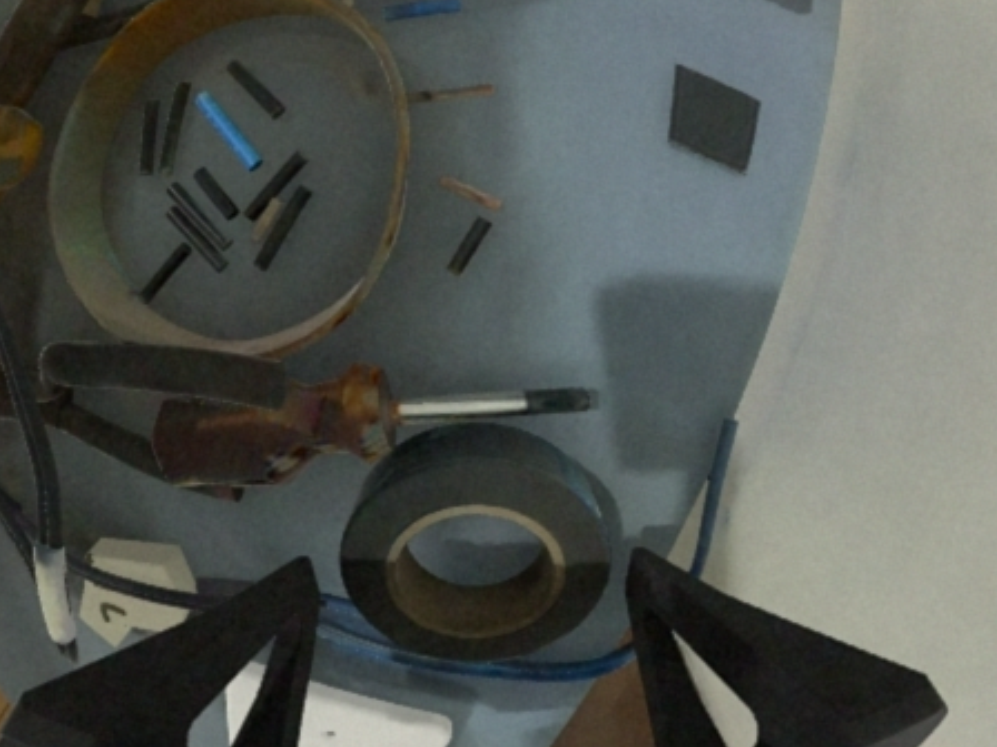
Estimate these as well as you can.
Q: Relative to the TCP, is the surface at (279, 243) off to the right?
A: No
Q: hand lined up w/ the blue wires seen at (484, 672) to within 30mm?
A: No
Q: In a straight line, how far is the surface at (285, 1) from the fingertips? Use mm. Number only.
A: 132
Q: The gripper should point straight at the surface at (846, 619). How far must it move in each in-plane direction? Use mm. Number only. Use signs: + is right and down.
A: [253, 140]
Q: Measured only along the gripper's pointing direction, how far away from the fingertips is the blue wires seen at (484, 672)? Use mm. Number only.
A: 12
Q: What's the end-effector-frame vertical offset between the gripper's line and the surface at (279, 243)? Use mm. Number only. Positive means down.
A: -75
